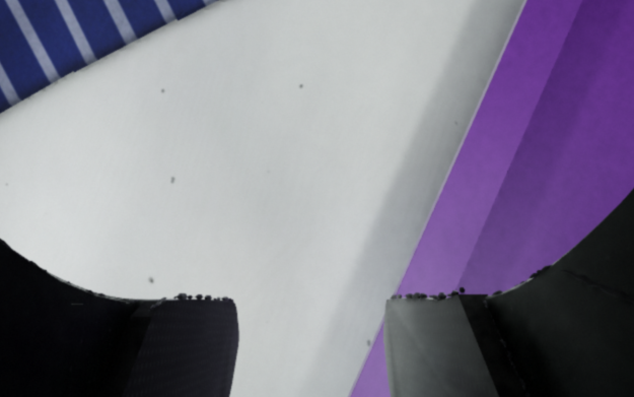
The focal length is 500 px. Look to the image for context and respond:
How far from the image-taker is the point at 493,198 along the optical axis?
8.41 inches

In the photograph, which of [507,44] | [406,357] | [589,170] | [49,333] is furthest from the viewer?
[589,170]

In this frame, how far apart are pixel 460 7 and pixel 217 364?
257 mm

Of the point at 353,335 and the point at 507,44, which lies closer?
the point at 507,44

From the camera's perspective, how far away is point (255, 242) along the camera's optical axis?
28.5 cm

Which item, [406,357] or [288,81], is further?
[288,81]

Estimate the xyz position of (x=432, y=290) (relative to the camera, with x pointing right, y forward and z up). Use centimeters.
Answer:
(4.9, 21.3, -3.9)

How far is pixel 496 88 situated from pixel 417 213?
0.089 meters

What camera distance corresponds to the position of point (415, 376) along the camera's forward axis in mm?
84

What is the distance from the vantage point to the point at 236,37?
0.292 metres

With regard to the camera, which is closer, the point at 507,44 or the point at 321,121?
the point at 507,44

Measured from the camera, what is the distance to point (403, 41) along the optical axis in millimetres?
287

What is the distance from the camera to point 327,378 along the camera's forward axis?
0.279 meters

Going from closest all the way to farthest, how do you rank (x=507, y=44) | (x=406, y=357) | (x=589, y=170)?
(x=406, y=357), (x=507, y=44), (x=589, y=170)

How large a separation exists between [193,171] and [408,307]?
22.5cm

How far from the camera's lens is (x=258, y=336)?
0.282 meters

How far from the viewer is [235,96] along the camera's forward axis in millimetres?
290

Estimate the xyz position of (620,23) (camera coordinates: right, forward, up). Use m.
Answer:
(0.171, 0.277, 0.098)

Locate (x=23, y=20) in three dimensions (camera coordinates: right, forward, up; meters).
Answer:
(-0.172, 0.293, 0.104)

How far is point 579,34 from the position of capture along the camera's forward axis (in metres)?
0.278

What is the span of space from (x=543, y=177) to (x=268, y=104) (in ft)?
0.525

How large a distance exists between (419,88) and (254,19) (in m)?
0.105

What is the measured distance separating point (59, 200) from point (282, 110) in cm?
14.0
